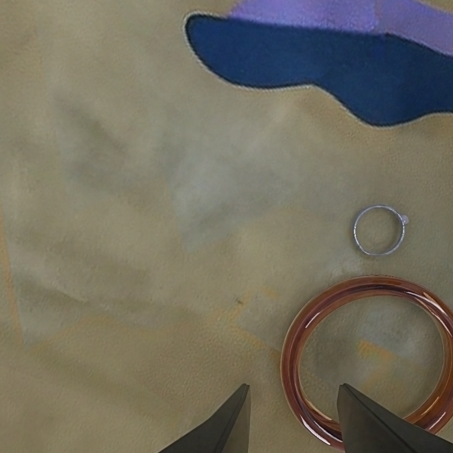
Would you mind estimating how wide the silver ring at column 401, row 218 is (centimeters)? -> 2.1 centimetres
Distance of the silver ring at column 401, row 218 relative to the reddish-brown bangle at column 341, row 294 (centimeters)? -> 3.9 centimetres
